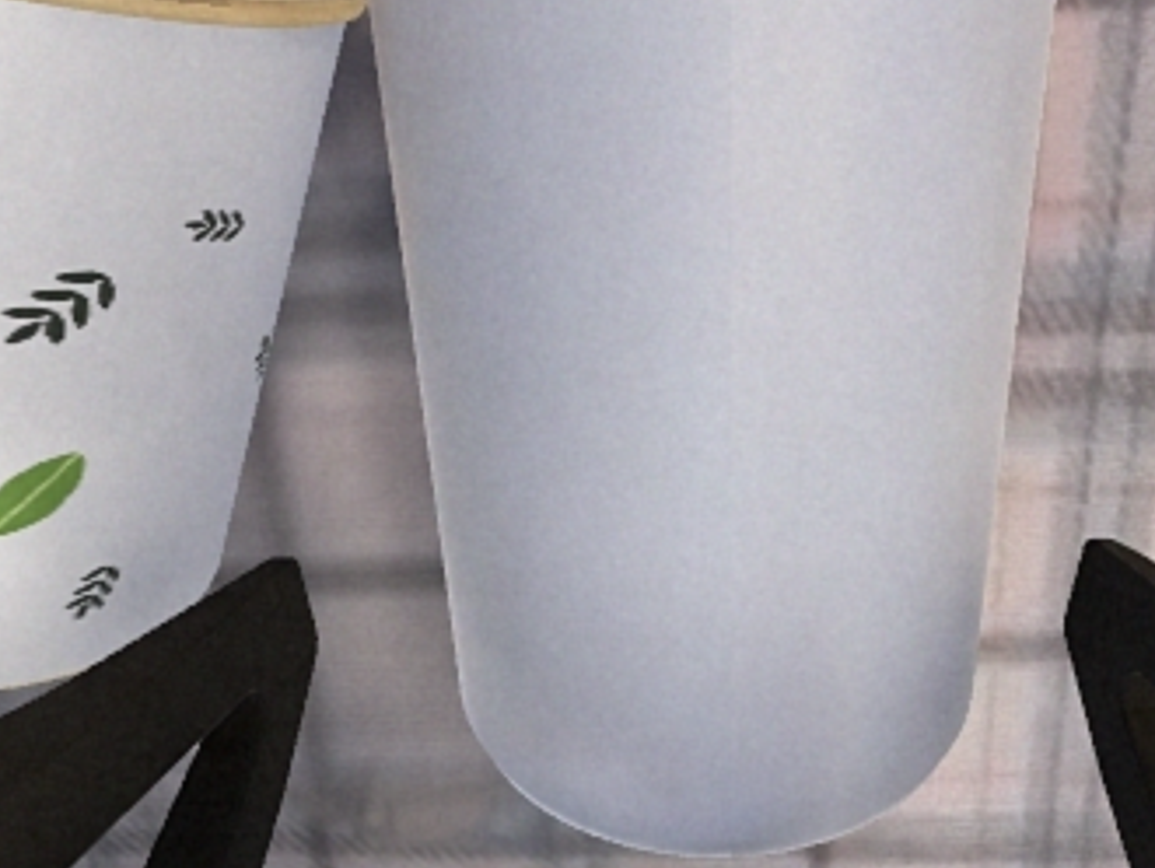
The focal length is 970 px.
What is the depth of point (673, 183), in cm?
7.7
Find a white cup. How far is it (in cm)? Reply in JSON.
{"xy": [607, 204], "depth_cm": 7.9}
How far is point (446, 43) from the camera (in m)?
0.08
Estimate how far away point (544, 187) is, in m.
0.08
